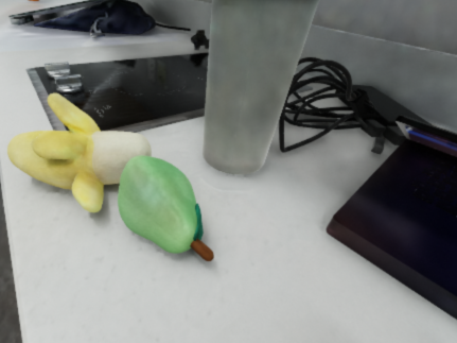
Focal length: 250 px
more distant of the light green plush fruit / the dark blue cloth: The dark blue cloth.
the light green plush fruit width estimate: 5.8 centimeters.
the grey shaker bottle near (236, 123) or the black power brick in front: The grey shaker bottle.
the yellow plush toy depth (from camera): 19.8 centimeters.
